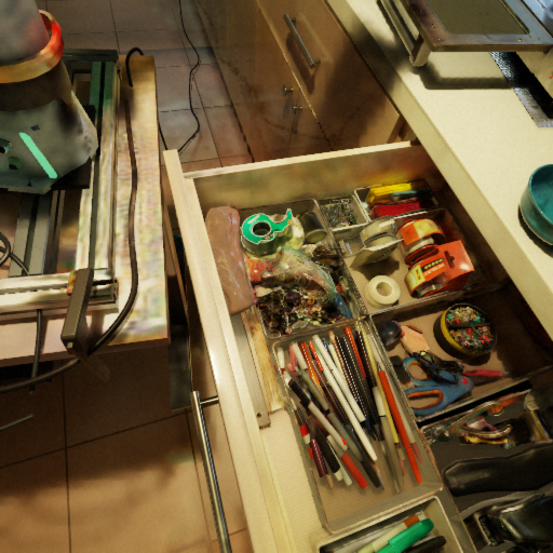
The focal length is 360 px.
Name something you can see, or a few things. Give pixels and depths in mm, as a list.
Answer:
- orange pen [406,444]: 455 mm

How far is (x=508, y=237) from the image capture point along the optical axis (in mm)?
432

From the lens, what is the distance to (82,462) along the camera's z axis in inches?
41.63

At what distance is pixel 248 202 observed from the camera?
0.583 meters

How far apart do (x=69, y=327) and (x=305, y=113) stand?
78.5cm

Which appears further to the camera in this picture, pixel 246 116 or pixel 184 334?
pixel 246 116

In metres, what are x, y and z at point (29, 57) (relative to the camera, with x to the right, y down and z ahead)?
(-0.272, -0.241, 0.394)

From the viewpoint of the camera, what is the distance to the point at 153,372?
120.1 centimetres

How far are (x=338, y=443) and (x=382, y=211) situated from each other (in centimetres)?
38.3

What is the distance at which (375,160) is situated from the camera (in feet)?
1.919

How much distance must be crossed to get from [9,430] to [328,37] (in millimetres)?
1360

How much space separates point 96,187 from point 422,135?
0.493m

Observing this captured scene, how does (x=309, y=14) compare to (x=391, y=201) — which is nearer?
(x=391, y=201)

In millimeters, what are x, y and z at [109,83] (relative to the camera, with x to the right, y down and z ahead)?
(-297, -343, 636)

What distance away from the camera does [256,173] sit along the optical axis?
1.736 ft

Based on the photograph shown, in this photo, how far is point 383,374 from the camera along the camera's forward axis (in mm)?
480

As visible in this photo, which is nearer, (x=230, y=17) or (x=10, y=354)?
(x=10, y=354)

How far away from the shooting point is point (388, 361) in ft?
1.616
